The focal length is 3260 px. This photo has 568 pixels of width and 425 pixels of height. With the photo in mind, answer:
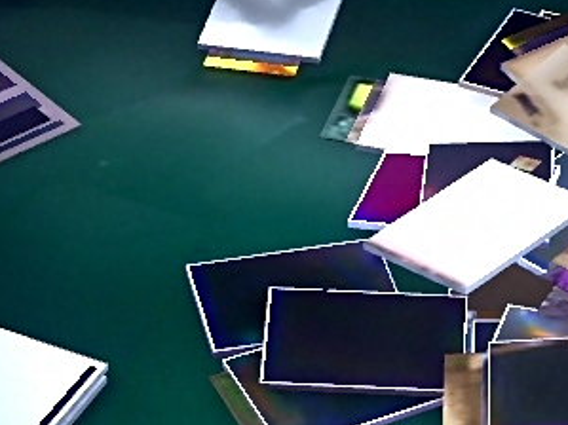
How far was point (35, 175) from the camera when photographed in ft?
3.631

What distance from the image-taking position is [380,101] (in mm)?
1133

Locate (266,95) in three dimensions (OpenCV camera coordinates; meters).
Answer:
(-0.006, -0.041, 1.142)

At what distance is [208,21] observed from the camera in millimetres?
1173

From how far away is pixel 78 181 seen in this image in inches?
43.46

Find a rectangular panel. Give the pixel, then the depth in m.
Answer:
(354, 344), 1.022 m

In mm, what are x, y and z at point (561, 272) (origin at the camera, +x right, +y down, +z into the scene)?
(87, 19, 1026)

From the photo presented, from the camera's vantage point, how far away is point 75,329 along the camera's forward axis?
1.042 meters

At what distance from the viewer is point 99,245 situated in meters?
1.076

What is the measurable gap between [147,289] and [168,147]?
7.8cm

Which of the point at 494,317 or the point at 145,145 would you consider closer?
the point at 494,317

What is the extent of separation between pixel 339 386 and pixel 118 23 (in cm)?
22.3

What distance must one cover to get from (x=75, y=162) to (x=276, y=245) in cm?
8.3

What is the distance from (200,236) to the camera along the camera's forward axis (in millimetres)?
1079

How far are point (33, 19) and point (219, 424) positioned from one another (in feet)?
0.764

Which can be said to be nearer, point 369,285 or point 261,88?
point 369,285

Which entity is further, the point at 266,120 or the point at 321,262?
the point at 266,120

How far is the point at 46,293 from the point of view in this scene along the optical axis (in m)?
1.056
